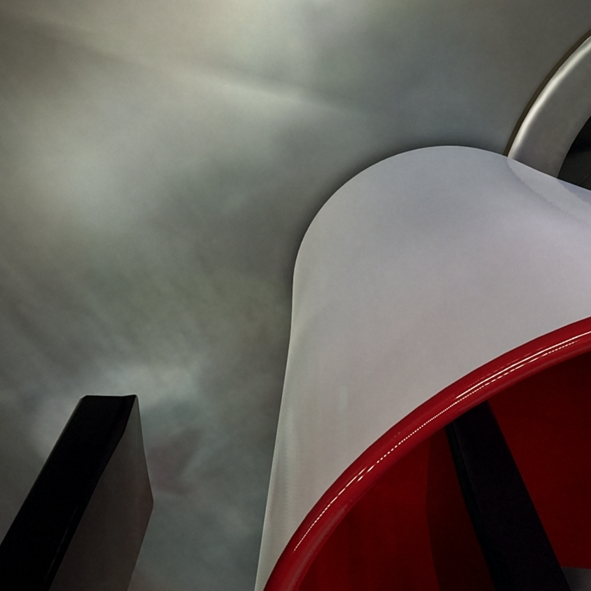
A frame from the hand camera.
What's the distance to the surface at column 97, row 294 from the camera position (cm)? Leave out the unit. 17.0
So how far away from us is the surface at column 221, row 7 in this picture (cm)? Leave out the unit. 14.2
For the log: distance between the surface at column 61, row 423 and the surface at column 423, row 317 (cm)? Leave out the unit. 14.7
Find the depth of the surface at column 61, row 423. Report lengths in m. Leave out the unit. 0.185
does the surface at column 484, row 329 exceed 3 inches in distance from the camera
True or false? False.
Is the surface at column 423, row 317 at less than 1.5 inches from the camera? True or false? False.
